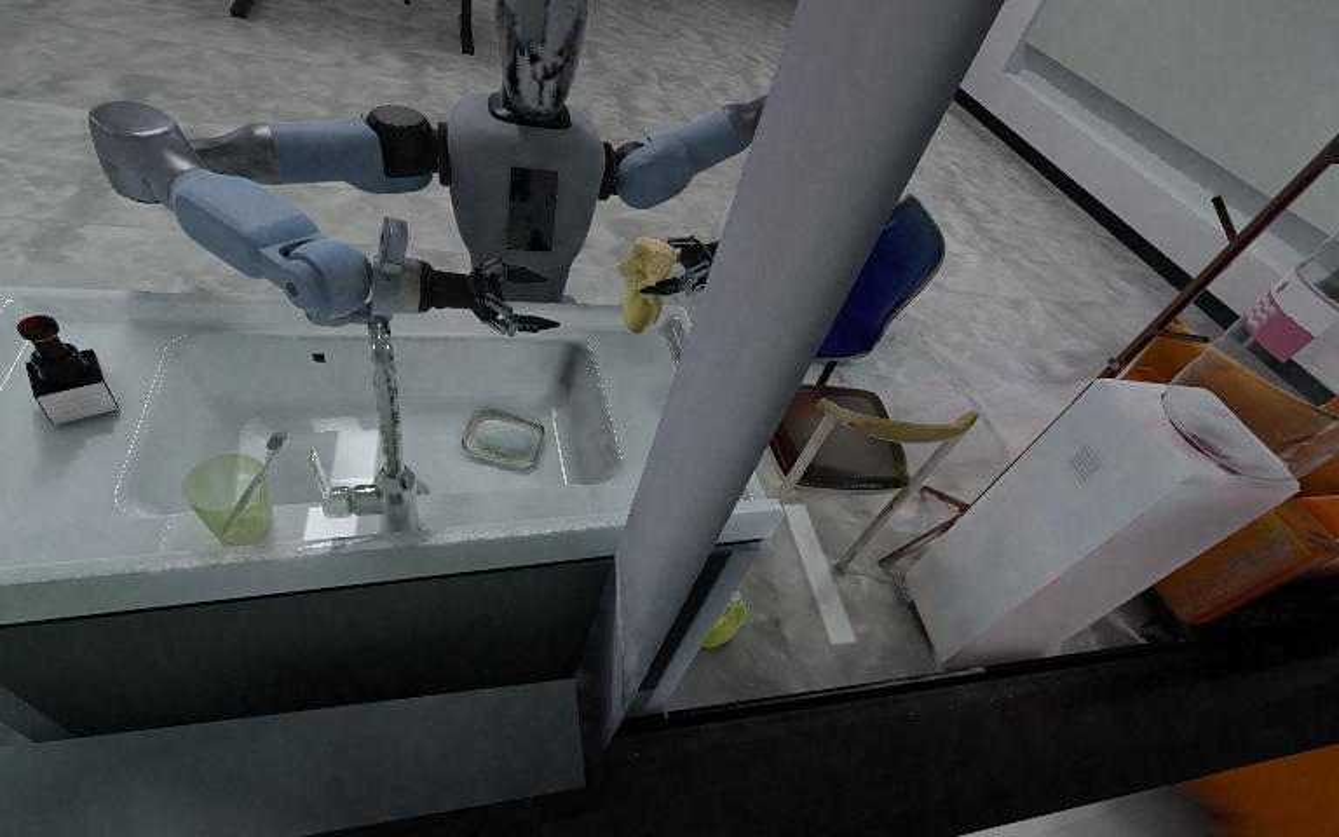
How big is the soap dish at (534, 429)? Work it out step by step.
Real size ≈ 13.0 cm
Opposite edges: (467, 428), (540, 448)
Apparent size = sqrt((540 - 467)^2 + (448 - 428)^2) = 76 px
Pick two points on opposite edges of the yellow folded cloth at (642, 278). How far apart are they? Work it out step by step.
Real size ≈ 14.3 cm
Opposite edges: (629, 327), (653, 238)
Apparent size = sqrt((653 - 629)^2 + (327 - 238)^2) = 92 px
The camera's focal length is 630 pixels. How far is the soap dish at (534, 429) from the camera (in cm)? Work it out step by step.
Distance from the camera = focal length * real size / apparent size = 630 * 13.0 / 76 = 107.8 cm
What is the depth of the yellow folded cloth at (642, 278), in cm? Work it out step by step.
Distance from the camera = focal length * real size / apparent size = 630 * 14.3 / 92 = 97.9 cm
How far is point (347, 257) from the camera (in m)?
0.78
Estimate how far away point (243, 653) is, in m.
0.83
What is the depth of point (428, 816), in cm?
125.0
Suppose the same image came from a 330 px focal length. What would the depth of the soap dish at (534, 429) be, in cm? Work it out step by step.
Distance from the camera = focal length * real size / apparent size = 330 * 13.0 / 76 = 56.4 cm
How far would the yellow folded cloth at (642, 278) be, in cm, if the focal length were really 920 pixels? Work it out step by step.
Distance from the camera = focal length * real size / apparent size = 920 * 14.3 / 92 = 143.0 cm
